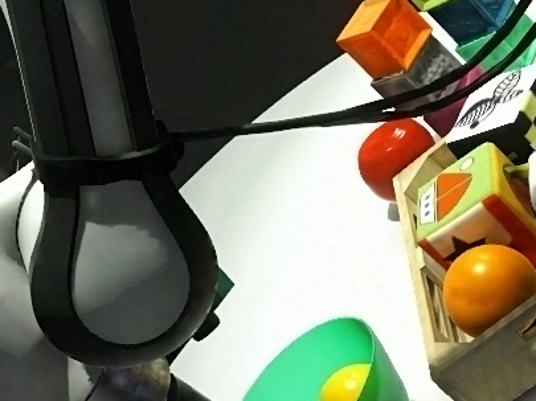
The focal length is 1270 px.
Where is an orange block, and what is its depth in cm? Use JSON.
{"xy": [381, 43], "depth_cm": 114.7}
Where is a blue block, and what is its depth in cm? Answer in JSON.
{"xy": [473, 20], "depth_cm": 122.0}
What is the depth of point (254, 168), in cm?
159.9
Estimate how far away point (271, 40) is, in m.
2.351
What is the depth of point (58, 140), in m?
0.640
